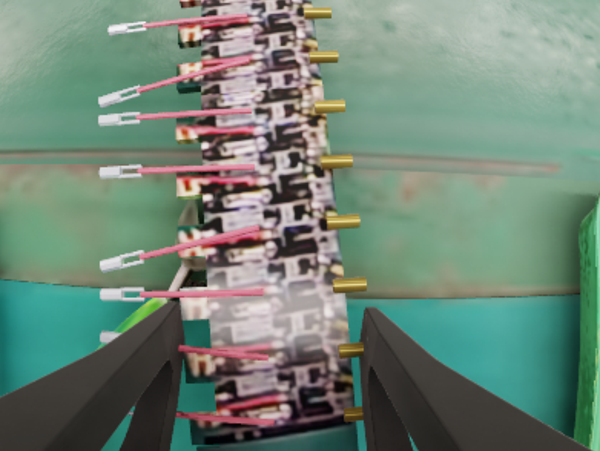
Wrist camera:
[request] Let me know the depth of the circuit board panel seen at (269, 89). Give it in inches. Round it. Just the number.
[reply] 5
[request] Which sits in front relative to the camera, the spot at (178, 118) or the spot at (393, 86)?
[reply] spot at (178, 118)
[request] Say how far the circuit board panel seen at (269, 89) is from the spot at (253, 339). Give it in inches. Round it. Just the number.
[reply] 3
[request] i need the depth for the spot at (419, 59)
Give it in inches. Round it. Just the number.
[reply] 8
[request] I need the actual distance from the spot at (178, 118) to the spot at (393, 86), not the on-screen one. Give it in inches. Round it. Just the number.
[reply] 4
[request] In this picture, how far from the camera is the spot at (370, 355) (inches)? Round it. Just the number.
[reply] 4
